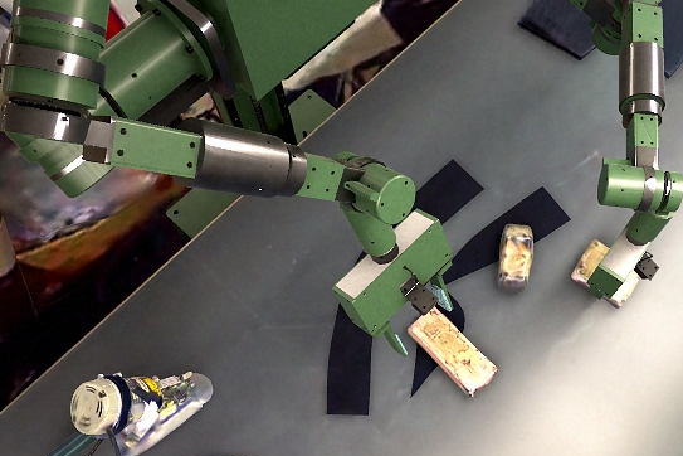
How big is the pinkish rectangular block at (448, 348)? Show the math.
Actual span ≈ 14.5 cm
Edge pixels: (418, 318), (485, 385)
Apparent span = √((485 - 418)² + (385 - 318)²) = 95 px
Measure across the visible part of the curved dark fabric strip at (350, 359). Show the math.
Actual span ≈ 6.8 cm
Edge pixels: (328, 358), (370, 361)
Apparent span = √((370 - 328)² + (361 - 358)²) = 42 px
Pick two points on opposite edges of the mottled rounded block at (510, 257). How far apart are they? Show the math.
Actual span ≈ 5.2 cm
Edge pixels: (499, 257), (531, 258)
Apparent span = √((531 - 499)² + (258 - 257)²) = 32 px
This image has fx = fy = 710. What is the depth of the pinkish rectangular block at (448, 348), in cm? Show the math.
Depth = focal length · actual span / apparent span = 710 · 14.5 / 95 = 108.4 cm
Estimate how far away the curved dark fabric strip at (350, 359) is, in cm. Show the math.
Depth = focal length · actual span / apparent span = 710 · 6.8 / 42 = 115.0 cm
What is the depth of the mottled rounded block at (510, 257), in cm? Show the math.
Depth = focal length · actual span / apparent span = 710 · 5.2 / 32 = 115.4 cm
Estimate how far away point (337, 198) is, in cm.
72.4
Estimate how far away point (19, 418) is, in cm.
109.4
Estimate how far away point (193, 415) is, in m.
1.095
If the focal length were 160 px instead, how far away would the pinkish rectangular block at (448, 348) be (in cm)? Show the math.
Depth = focal length · actual span / apparent span = 160 · 14.5 / 95 = 24.4 cm
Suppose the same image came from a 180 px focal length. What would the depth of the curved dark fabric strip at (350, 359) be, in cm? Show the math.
Depth = focal length · actual span / apparent span = 180 · 6.8 / 42 = 29.1 cm
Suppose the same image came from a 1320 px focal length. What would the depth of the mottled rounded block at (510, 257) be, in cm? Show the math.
Depth = focal length · actual span / apparent span = 1320 · 5.2 / 32 = 214.5 cm
